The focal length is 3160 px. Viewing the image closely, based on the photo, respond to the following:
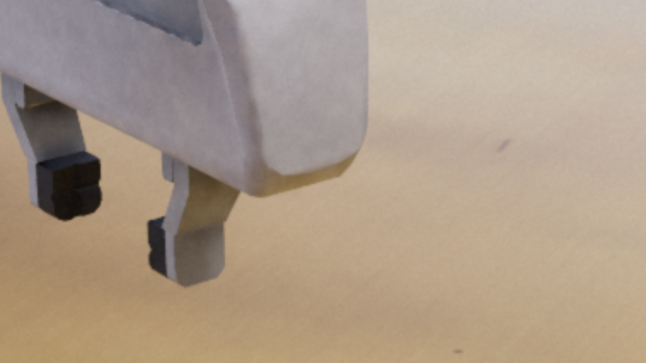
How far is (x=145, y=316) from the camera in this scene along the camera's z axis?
1.162m

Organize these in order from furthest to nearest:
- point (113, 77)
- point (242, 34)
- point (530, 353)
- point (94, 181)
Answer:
point (530, 353), point (94, 181), point (113, 77), point (242, 34)

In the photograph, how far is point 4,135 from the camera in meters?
1.380

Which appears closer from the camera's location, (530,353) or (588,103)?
(530,353)

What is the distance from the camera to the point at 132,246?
1239 millimetres

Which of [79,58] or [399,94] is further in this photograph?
[399,94]

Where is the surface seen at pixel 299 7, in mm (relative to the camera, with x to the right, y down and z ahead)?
(-6, -47, 860)

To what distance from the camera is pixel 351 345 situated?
1.139 metres

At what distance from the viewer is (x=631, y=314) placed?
46.46 inches

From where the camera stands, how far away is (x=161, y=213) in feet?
4.200

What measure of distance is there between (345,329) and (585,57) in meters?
0.420

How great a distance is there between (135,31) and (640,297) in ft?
1.168

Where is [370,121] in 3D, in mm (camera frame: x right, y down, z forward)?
(21, -27, 1419)

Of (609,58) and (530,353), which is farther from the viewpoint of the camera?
(609,58)

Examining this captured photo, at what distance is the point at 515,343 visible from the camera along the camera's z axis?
114.6 centimetres

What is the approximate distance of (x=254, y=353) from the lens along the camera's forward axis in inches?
44.40

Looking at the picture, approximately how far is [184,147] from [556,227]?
41.0 centimetres

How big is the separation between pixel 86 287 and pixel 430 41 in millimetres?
409

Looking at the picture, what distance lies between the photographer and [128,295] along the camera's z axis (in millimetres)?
1183

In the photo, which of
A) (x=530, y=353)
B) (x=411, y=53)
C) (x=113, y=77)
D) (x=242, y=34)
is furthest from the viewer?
(x=411, y=53)

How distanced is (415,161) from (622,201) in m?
0.099

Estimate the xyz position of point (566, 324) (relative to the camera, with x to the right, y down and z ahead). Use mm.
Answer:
(90, 53, 1167)

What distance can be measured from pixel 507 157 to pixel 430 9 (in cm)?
26.4
